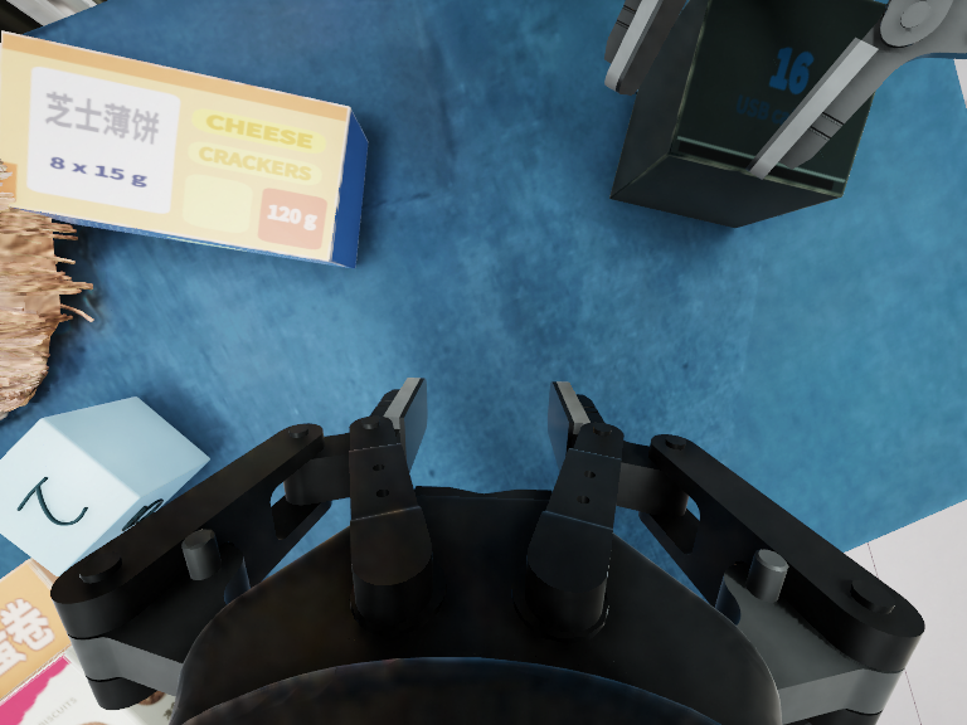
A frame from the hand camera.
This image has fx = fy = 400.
Q1. Left/right offset of point [125, 461] with respect to the end effector (cm)?
A1. left 22.5

Q2. Left/right offset of point [90, 81] with respect to the end effector (cm)?
A2. left 23.2

Q3. Left/right offset of point [719, 15] with respect to the end effector (cm)?
A3. right 11.8

Q4. After a 8.4 cm push forward along its pointing axis, is the end effector still shy of point [90, 81]? Reply YES or NO.
A4. YES

